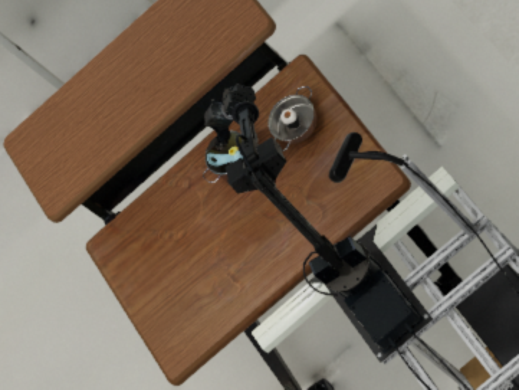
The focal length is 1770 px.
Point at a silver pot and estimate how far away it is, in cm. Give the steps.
Location: (304, 102)
Opposite edges: (270, 133), (313, 107)
Size in pixels = sqrt((313 - 270)^2 + (133 - 107)^2) = 50 px
Physical size: about 10.1 cm
Depth = focal length * physical size / size in pixels = 1770 * 10.1 / 50 = 357.5 cm
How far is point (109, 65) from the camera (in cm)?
370.7
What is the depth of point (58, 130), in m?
3.709
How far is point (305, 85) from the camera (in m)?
3.589
